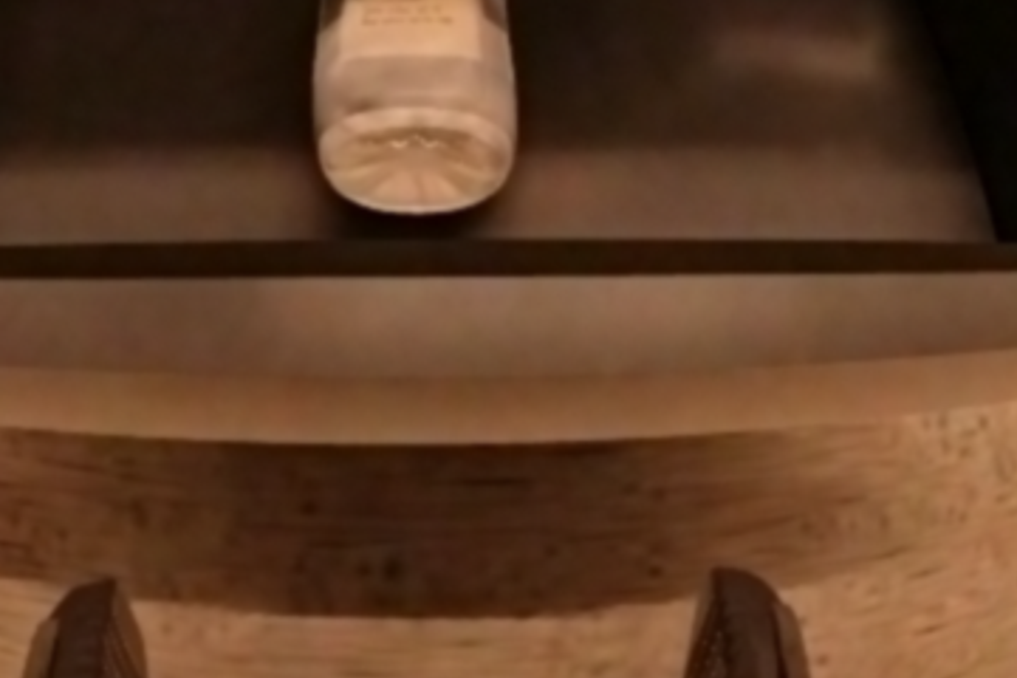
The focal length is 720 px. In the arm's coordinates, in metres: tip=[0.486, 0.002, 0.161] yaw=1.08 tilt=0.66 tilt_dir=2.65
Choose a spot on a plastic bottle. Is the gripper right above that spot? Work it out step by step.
Plastic bottle: pixel (413, 103)
Spot straight below the gripper: (423, 540)
Gap right in the picture ≈ 0.000 m
Gap up in the picture ≈ 0.121 m
Picture right, in the arm's axes = (cos(yaw), sin(yaw)) = (cos(1.08), sin(1.08)) = (0.471, 0.882)
Picture up, in the arm's axes = (-sin(yaw), cos(yaw)) = (-0.882, 0.471)
Move = gap right × picture right + gap up × picture up = 0.000 × (0.471, 0.882) + 0.121 × (-0.882, 0.471) = (-0.107, 0.057) m
New position = tip + move = (0.486, 0.002) + (-0.107, 0.057) = (0.379, 0.059) m
Length of the move = √((-0.107)² + 0.057²) = 0.121 m
Lined up (within 0.02 m)? 0.121 ≥ 0.02, so no
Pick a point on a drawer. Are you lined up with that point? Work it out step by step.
Drawer: pixel (815, 235)
Spot straight below the gripper: (423, 540)
Gap right in the picture ≈ 0.149 m
Gap up in the picture ≈ 0.110 m
Picture right, in the arm's axes = (cos(yaw), sin(yaw)) = (cos(1.08), sin(1.08)) = (0.471, 0.882)
Picture up, in the arm's axes = (-sin(yaw), cos(yaw)) = (-0.882, 0.471)
Move = gap right × picture right + gap up × picture up = 0.149 × (0.471, 0.882) + 0.110 × (-0.882, 0.471) = (-0.027, 0.183) m
New position = tip + move = (0.486, 0.002) + (-0.027, 0.183) = (0.459, 0.185) m
Length of the move = √((-0.027)² + 0.183²) = 0.185 m
Lined up (within 0.02 m)? 0.185 ≥ 0.02, so no
